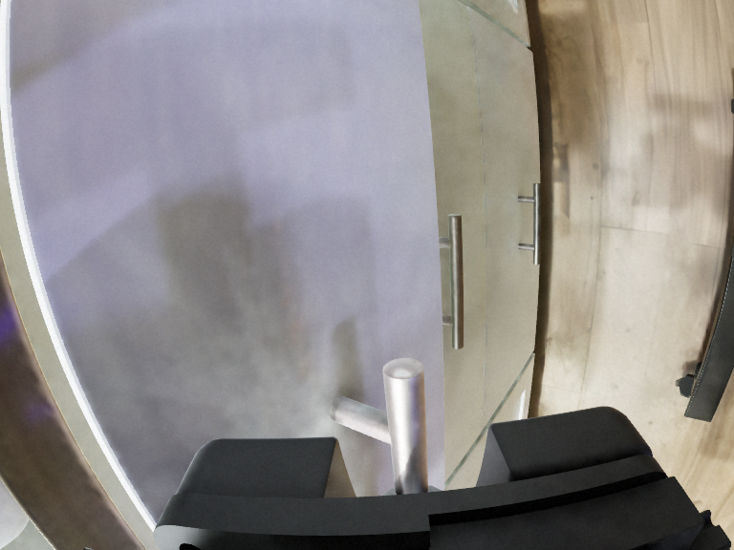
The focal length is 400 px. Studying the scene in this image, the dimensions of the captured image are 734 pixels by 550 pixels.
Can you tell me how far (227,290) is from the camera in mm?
98

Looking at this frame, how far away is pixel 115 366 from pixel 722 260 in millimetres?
938

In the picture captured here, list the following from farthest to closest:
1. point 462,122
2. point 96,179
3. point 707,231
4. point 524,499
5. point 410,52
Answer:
1. point 707,231
2. point 462,122
3. point 410,52
4. point 96,179
5. point 524,499

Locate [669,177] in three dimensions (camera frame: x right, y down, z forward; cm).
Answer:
(59.8, -20.8, 63.2)

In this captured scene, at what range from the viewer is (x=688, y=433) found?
0.712 metres

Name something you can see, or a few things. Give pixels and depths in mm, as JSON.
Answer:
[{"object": "drawer", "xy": [498, 111], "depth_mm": 490}]

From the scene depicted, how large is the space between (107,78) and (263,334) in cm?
7.7

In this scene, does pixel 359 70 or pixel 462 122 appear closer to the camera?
pixel 359 70

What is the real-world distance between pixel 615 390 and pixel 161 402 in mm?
1015

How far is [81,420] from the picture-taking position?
158mm

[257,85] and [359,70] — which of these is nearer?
[257,85]

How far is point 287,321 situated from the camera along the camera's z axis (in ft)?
0.380

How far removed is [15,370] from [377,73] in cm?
18.0

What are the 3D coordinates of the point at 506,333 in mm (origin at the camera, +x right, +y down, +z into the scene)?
(220, 91, 608)

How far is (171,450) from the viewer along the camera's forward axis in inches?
3.40

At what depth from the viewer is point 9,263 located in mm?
128

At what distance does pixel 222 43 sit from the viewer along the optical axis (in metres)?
0.086

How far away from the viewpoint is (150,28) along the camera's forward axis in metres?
0.070
